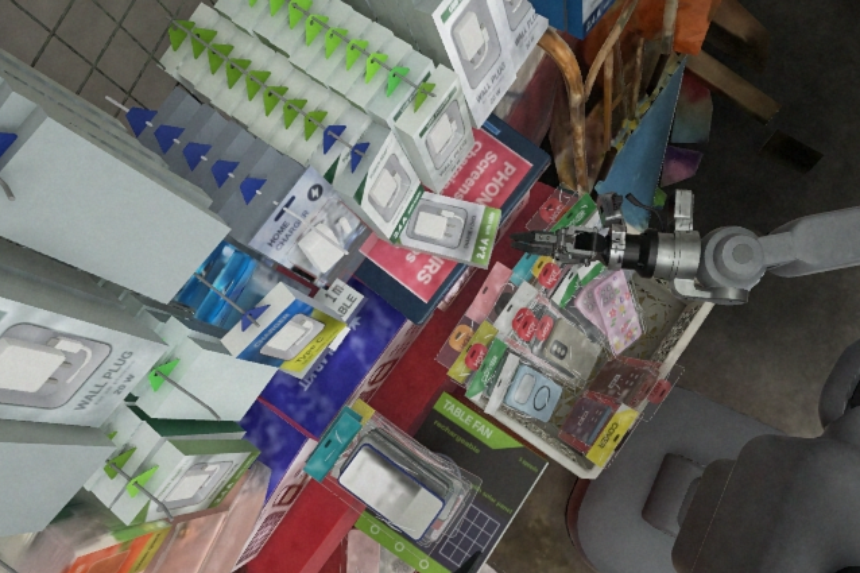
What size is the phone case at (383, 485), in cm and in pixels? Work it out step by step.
Actual size ~ 23.4 cm
Opposite edges: (323, 441), (445, 532)
Size in the image = sqrt((445 - 323)**2 + (532 - 441)**2) = 152 px
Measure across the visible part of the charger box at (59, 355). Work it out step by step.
Actual size ~ 10.1 cm
Opposite edges: (39, 421), (76, 304)
Size in the image = sqrt((76 - 39)**2 + (421 - 304)**2) = 123 px
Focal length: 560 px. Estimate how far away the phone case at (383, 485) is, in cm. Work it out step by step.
Distance = focal length * actual size / size in the image = 560 * 23.4 / 152 = 86.2 cm
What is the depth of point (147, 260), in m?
0.484
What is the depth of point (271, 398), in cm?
90.9
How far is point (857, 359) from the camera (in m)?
0.674
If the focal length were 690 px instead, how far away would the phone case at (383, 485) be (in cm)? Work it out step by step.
Distance = focal length * actual size / size in the image = 690 * 23.4 / 152 = 106.2 cm
